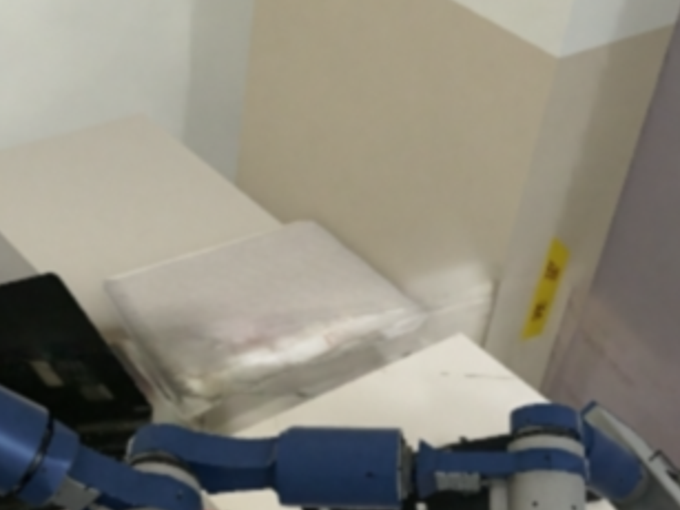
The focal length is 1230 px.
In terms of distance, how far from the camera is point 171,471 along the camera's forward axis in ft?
2.90

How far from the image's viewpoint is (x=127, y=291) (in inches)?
60.15

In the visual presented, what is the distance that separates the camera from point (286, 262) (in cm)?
162.6

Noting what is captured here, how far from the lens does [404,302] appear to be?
1600mm

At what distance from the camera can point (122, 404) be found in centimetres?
137.6

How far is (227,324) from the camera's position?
1.50m

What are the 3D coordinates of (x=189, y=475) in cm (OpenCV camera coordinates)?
(-11.0, 16.1, 89.1)

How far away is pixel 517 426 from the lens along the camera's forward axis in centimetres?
88.9

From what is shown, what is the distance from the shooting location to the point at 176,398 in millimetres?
1430

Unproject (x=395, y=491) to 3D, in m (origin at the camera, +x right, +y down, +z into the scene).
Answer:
(0.039, 0.167, 0.873)
